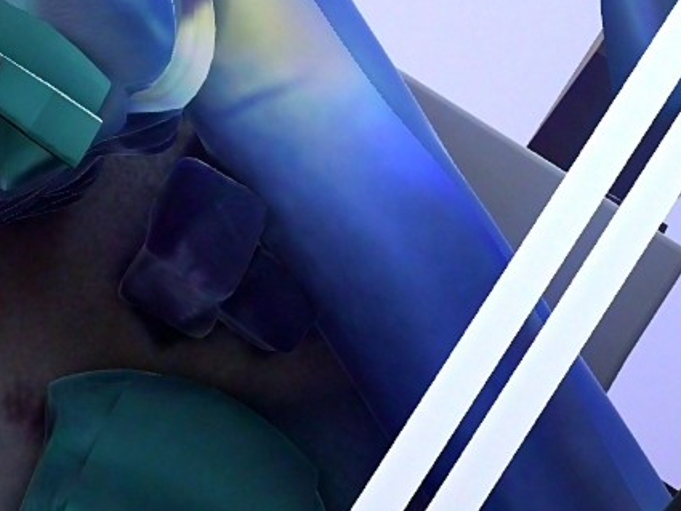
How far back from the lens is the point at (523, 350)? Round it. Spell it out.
Three hundred seventy-six centimetres.
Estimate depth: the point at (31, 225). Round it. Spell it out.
Three hundred ninety-four centimetres.
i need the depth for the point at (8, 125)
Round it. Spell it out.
Three hundred sixty-four centimetres.
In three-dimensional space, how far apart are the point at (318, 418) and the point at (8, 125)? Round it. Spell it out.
Forty-seven centimetres.
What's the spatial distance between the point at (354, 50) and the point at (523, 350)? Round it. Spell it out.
Thirty centimetres.
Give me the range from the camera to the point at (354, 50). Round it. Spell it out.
Three hundred eighty-one centimetres.
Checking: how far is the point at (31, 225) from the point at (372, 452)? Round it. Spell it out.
Thirty-seven centimetres.
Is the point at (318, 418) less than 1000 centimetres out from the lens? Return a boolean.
True
